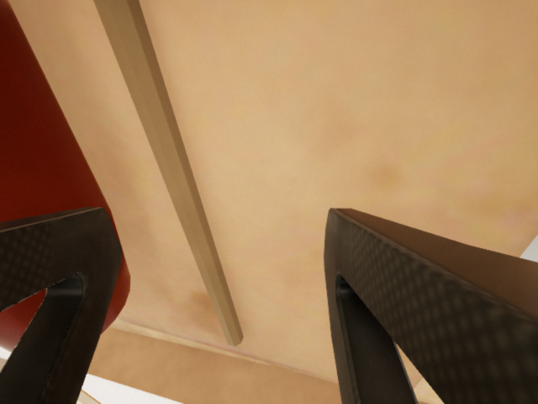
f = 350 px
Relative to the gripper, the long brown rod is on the left.
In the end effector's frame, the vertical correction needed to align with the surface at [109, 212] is 18 millimetres down.
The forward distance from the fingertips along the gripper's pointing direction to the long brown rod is 29 millimetres.
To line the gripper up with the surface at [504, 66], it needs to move 54 millimetres right.
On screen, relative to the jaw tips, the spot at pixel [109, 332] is lower.
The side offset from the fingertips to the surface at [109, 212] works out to 44 millimetres left.
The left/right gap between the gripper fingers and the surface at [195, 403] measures 39 millimetres left.
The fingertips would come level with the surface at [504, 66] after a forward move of 7 millimetres.
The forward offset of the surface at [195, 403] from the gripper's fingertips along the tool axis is 85 millimetres.
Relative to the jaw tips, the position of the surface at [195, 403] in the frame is lower.
